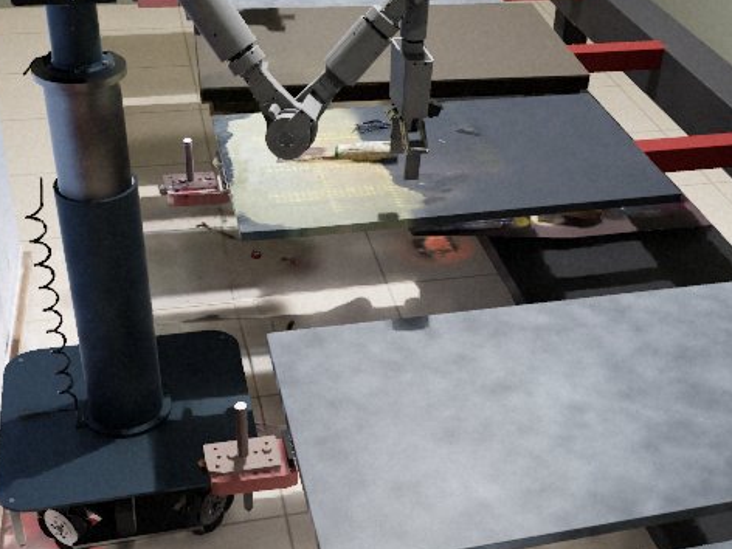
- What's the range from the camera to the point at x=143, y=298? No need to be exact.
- around 2.2 m
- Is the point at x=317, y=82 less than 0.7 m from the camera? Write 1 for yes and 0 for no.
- 0
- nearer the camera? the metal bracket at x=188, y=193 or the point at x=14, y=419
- the metal bracket at x=188, y=193
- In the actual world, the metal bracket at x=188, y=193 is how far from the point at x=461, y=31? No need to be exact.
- around 0.8 m
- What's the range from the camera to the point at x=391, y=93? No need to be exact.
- around 1.7 m
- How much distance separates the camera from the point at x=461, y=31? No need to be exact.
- around 2.4 m
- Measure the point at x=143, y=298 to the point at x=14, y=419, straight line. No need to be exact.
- around 0.4 m
